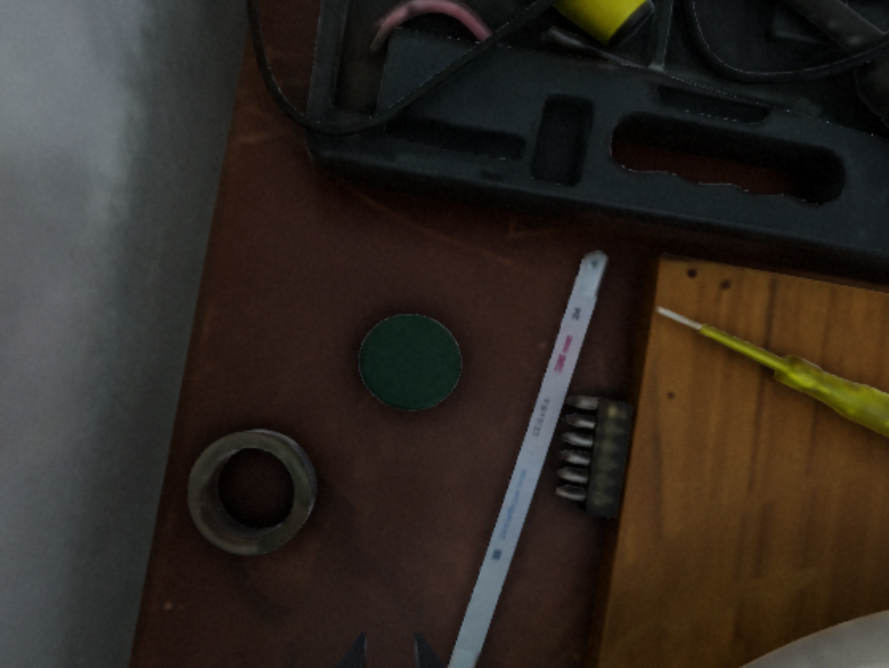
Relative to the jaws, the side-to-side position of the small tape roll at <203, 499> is 7.4 cm to the left.
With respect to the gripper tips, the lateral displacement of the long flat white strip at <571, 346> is 7.9 cm to the right.
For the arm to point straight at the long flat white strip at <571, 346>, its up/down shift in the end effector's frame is 10.3 cm up.
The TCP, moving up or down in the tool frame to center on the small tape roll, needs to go 4.1 cm up.
